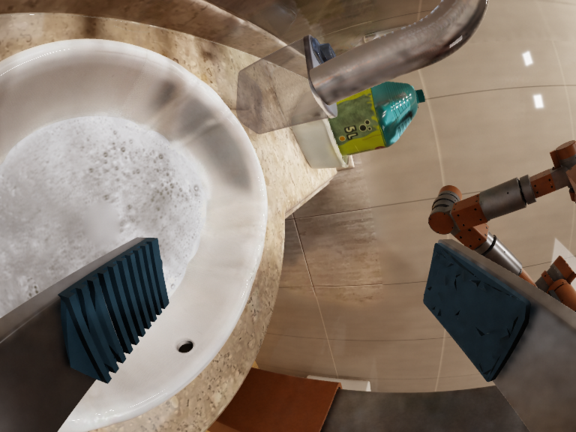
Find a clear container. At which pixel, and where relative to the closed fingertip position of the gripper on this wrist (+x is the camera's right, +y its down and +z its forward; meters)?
[280, 73], offset (-0.014, -0.237, 0.270)

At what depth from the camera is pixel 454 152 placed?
67.6 centimetres

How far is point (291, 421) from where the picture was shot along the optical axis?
0.291 meters

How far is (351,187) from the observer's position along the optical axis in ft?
2.849

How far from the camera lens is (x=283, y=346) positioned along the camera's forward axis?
52.04 inches

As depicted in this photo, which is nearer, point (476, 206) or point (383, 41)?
point (383, 41)

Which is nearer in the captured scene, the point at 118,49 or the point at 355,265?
the point at 118,49

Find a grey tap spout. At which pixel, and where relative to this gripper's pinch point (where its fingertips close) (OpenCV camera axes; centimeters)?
(445, 28), offset (5.9, -9.2, -0.9)

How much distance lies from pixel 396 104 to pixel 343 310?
2.905 feet

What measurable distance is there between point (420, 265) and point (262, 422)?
2.570 ft

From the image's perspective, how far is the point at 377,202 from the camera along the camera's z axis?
84.6cm

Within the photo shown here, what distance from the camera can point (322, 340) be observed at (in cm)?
117.8

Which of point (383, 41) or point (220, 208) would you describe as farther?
point (220, 208)

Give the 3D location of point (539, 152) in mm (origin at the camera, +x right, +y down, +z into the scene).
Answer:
(850, -214, 526)

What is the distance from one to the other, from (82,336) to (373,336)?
1.226 m

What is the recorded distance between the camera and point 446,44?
7.0cm

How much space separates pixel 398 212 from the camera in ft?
2.705

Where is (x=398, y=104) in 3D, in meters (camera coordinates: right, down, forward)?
(0.248, -0.250, 0.490)

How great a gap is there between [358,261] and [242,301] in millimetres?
724
